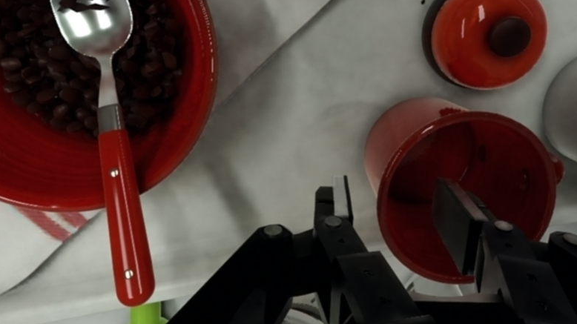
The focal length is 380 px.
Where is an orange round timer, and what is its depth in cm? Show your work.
Position in the image: (505, 27)
Edge pixels: (425, 15), (542, 52)
Apparent size = √((542 - 425)² + (52 - 15)²) = 123 px
Physical size ≈ 7.0 cm
Depth = focal length × physical size / apparent size = 380 × 7.0 / 123 = 21.6 cm
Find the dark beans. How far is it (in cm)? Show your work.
Position in the image: (142, 58)
Edge pixels: (144, 12), (153, 124)
Apparent size = √((153 - 144)² + (124 - 12)²) = 112 px
Physical size ≈ 6.8 cm
Depth = focal length × physical size / apparent size = 380 × 6.8 / 112 = 23.1 cm
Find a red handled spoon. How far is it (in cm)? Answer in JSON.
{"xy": [127, 248], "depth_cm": 18.2}
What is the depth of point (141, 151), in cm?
22.3
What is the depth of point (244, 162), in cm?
26.1
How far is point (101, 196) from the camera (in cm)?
20.1
